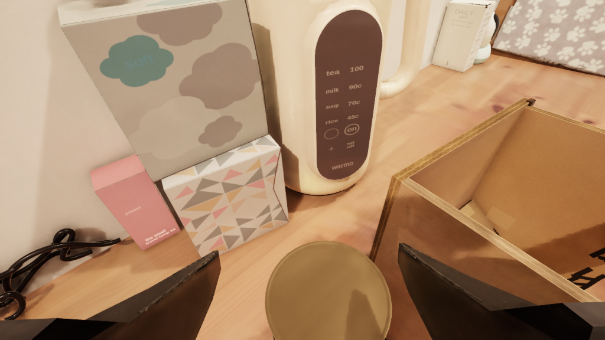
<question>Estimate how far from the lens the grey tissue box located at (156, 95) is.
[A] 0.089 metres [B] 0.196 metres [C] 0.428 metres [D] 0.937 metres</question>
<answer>[B] 0.196 metres</answer>
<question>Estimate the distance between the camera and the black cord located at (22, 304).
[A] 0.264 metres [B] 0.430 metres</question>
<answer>[A] 0.264 metres</answer>
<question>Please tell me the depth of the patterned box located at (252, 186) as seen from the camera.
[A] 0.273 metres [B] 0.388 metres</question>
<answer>[A] 0.273 metres</answer>
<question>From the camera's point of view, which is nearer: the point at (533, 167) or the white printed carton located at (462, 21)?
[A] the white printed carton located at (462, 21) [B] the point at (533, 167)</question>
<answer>[B] the point at (533, 167)</answer>
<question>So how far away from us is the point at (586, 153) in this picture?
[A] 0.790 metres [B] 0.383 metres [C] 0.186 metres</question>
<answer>[C] 0.186 metres</answer>
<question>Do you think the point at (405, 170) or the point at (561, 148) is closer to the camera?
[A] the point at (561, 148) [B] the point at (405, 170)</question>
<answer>[B] the point at (405, 170)</answer>
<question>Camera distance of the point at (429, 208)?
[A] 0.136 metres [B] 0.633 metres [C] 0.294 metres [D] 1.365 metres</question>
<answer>[A] 0.136 metres</answer>
